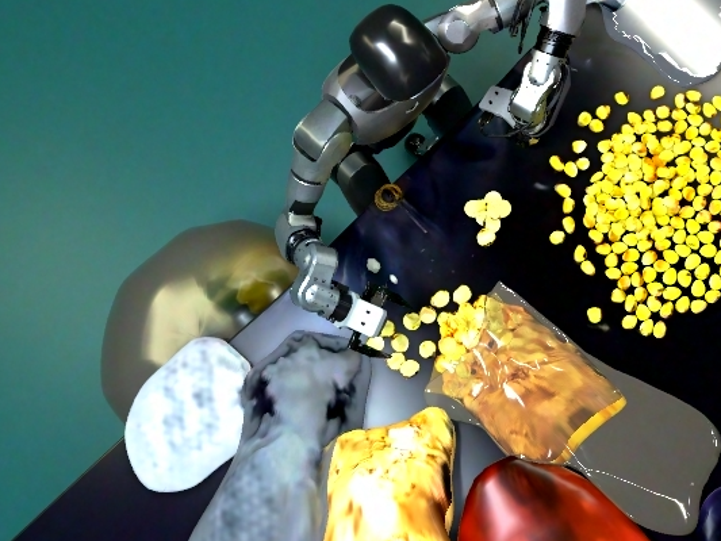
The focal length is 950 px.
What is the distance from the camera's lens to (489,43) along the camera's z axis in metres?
2.632

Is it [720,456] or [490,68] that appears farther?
[490,68]

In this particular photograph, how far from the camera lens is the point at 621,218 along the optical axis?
68.15 inches

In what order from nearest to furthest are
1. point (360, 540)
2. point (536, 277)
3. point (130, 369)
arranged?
point (360, 540) → point (536, 277) → point (130, 369)

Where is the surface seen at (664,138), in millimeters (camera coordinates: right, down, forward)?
(557, -241, 1742)

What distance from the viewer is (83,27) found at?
2854 mm

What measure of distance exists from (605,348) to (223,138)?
1400 millimetres

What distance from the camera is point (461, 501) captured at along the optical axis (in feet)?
5.634

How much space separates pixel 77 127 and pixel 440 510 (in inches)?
68.07

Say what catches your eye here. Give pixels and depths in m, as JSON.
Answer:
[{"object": "clear plastic bag", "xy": [671, 3], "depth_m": 1.759}]

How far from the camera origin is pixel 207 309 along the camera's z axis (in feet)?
6.315

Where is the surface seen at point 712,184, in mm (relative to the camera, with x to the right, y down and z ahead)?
(640, -156, 1734)

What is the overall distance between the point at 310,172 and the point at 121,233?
4.309 ft

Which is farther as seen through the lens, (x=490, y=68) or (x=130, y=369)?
(x=490, y=68)

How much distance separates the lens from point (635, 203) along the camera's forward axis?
1725 millimetres

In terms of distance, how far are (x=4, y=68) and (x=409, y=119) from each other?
1760mm

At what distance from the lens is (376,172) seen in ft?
6.337

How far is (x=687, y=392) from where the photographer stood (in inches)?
66.28
